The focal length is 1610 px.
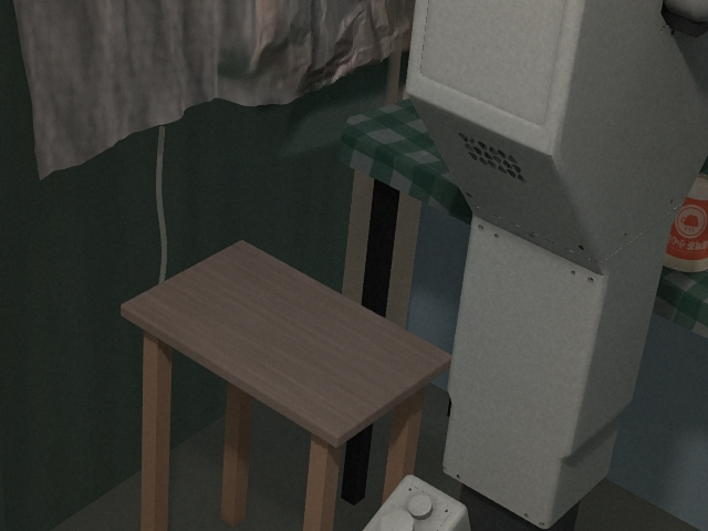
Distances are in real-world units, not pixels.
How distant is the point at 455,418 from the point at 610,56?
0.623 m

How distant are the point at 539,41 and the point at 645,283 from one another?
0.478m

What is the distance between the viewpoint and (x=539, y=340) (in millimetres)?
1878

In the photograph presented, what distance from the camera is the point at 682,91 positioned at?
1734 millimetres

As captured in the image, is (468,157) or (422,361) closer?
(468,157)

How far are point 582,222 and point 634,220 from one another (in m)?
0.128

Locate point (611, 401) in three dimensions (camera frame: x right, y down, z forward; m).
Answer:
(0.313, 0.165, 1.961)

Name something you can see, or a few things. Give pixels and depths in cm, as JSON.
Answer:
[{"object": "wooden stool", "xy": [324, 344], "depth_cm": 230.7}]

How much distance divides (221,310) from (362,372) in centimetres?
24.2

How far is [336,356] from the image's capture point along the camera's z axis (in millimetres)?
2286

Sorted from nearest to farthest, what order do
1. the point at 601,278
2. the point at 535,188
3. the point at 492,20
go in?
the point at 492,20
the point at 535,188
the point at 601,278

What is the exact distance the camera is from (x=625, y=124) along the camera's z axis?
1.649 m

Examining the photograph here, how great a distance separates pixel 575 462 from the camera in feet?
6.499

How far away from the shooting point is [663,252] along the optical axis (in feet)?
6.210

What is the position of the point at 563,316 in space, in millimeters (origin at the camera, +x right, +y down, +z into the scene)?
(240, 59, 1841)

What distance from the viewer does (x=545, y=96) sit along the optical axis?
5.006ft

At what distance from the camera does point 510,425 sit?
196.3cm

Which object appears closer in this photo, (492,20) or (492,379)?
(492,20)
